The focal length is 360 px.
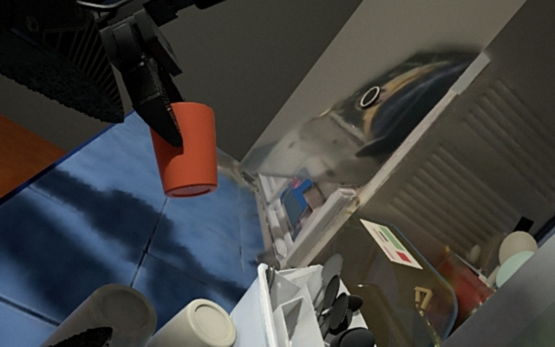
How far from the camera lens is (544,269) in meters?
0.110

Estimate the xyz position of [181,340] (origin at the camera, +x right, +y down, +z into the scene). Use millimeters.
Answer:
(-77, 134, 290)

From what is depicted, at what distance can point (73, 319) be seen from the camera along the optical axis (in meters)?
0.247

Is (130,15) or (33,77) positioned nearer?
(33,77)

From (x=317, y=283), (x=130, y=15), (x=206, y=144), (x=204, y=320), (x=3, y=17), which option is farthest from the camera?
(x=317, y=283)

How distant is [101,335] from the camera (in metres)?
0.154

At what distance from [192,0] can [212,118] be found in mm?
162

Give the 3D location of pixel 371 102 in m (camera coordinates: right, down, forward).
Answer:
(0.196, -0.148, 0.756)

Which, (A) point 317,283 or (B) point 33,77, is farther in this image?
(A) point 317,283

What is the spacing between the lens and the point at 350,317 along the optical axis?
49.1 centimetres

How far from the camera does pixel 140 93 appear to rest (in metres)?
0.329

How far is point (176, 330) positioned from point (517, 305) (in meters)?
0.258

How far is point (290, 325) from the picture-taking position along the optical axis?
1.876ft

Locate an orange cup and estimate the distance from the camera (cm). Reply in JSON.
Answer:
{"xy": [189, 160], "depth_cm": 35.0}

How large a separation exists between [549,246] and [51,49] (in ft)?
0.555

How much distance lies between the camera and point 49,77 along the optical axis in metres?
0.133

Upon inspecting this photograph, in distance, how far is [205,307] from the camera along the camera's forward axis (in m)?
0.323

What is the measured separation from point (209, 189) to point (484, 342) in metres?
0.303
